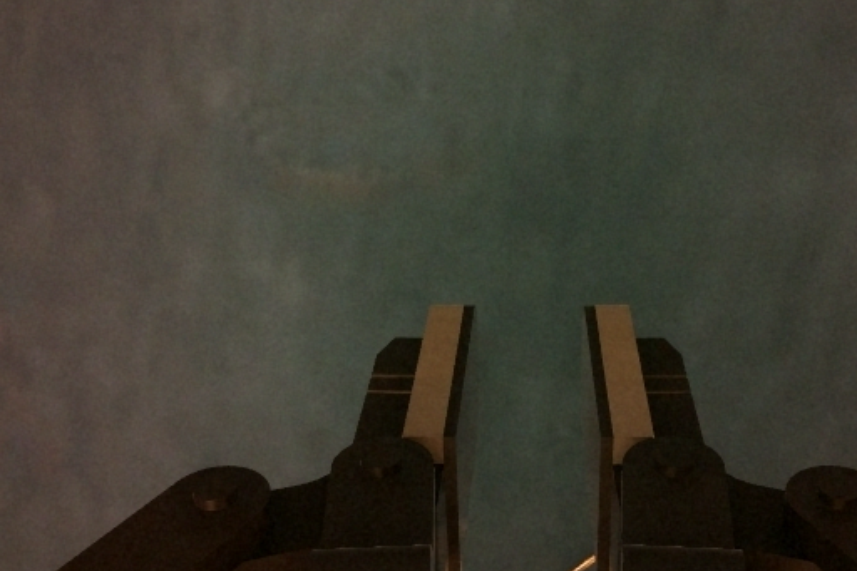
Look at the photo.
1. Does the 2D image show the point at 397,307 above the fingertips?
Yes.
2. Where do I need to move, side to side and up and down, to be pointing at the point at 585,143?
Move 1.0 centimeters to the right and 1.2 centimeters up to align with the point at 585,143.
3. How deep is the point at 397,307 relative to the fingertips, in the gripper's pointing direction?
6.7 centimeters along the approach axis.
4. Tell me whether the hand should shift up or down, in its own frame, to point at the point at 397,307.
To aim directly at the point at 397,307, the end effector must shift, in its own frame, down.
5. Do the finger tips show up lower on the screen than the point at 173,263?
Yes.
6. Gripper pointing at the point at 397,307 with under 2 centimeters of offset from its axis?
No.
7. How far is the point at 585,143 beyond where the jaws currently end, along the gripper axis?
The point at 585,143: 6.6 centimeters.
